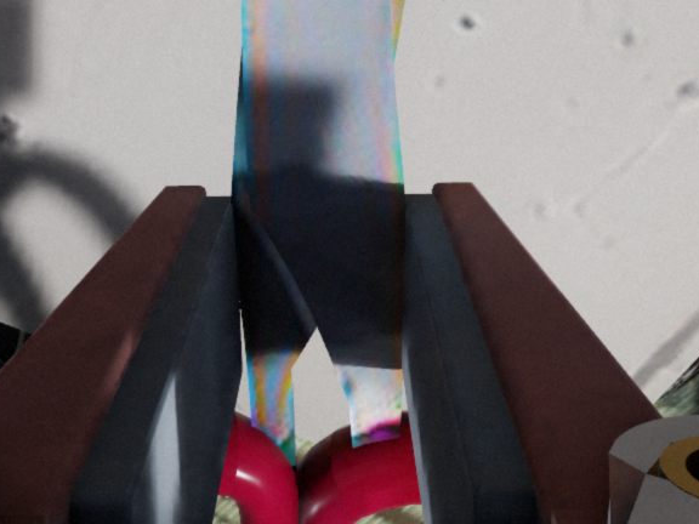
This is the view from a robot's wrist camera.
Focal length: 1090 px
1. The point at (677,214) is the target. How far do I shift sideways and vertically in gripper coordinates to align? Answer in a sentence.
It's 3.0 inches right and 1.1 inches down.
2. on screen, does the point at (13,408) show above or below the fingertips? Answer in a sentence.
The point at (13,408) appears below the fingertips in the shot.
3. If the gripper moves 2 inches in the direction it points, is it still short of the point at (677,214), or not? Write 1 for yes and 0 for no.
1
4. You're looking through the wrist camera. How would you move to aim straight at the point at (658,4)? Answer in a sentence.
It needs 2.6 inches right and 0.7 inches up.
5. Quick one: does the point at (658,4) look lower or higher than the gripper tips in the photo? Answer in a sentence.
The point at (658,4) is higher in the photo.
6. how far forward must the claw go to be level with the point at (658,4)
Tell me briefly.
4.5 inches.
